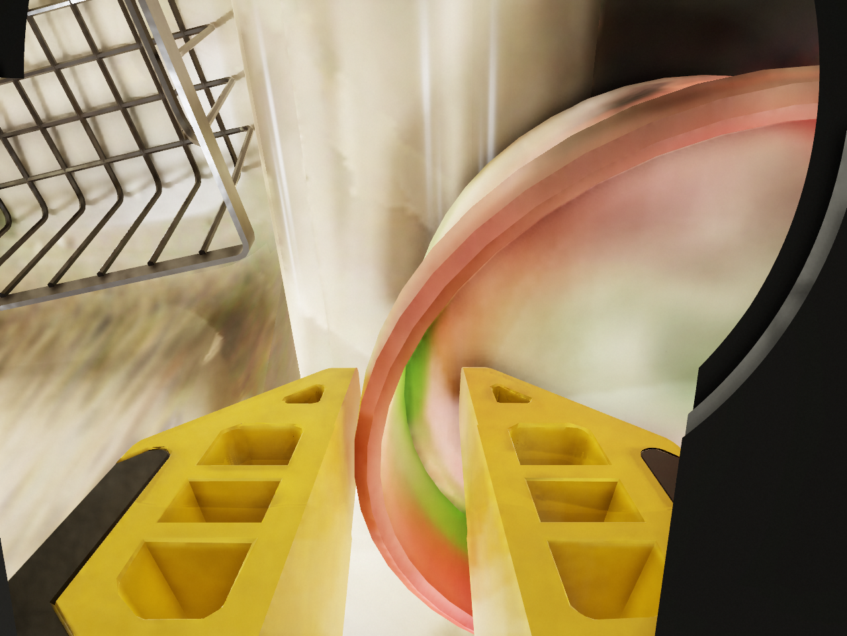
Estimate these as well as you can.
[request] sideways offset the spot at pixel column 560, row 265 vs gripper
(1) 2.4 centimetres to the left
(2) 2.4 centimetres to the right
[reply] (2)
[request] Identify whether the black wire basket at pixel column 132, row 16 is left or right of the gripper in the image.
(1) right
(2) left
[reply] (2)
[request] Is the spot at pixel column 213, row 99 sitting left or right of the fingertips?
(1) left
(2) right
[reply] (1)
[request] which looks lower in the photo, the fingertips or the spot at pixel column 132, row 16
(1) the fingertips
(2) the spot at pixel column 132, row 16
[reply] (1)
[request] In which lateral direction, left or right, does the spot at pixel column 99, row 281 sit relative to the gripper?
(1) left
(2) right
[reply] (1)
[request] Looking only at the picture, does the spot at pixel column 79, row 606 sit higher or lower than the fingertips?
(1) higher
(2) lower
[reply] (2)
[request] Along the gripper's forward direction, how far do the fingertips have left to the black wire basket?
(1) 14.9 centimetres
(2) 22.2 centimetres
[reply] (1)
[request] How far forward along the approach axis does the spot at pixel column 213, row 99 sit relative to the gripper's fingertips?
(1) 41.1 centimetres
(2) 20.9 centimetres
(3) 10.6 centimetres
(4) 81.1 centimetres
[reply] (2)
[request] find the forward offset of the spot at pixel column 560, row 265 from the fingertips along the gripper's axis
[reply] 0.6 centimetres
